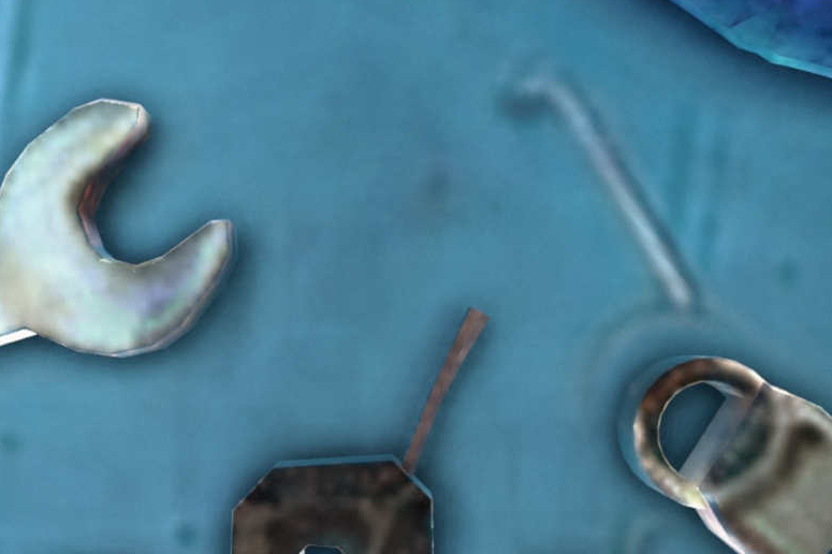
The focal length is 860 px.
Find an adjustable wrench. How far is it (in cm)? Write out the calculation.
Pixel: (778, 452)
Opposite edges: (696, 511), (789, 393)
Size in pixels = √((789 - 696)² + (511 - 393)²) = 150 px
True size ≈ 1.8 cm
Depth = focal length · true size / size in pixels = 860 · 1.8 / 150 = 10.3 cm
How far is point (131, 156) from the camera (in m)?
0.11
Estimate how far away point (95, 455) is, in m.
0.11
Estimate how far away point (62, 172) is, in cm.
10.7
